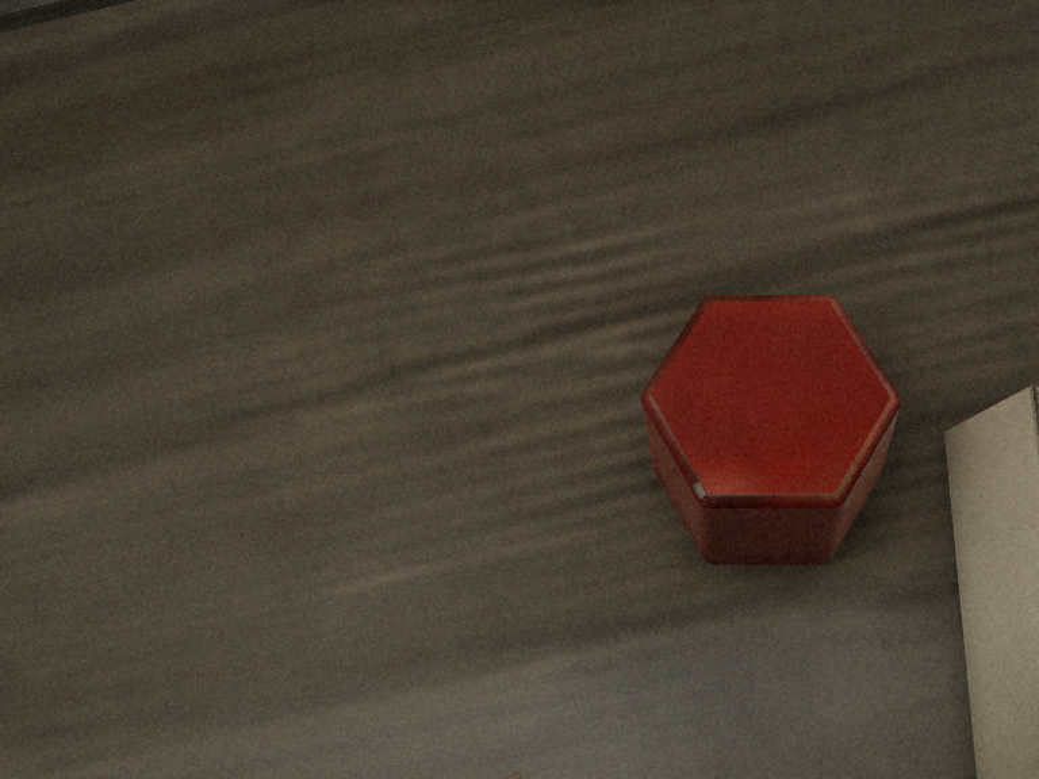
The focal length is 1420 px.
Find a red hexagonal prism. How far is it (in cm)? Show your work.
Pixel: (771, 403)
Edges: (646, 430), (892, 430)
Span in the image = 892 - 646 = 246 px
Physical span ≈ 4.1 cm
Distance from the camera = focal length × physical span / span in the image = 1420 × 4.1 / 246 = 23.7 cm
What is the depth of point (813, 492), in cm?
23.4
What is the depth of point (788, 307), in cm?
24.6
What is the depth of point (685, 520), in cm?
26.9
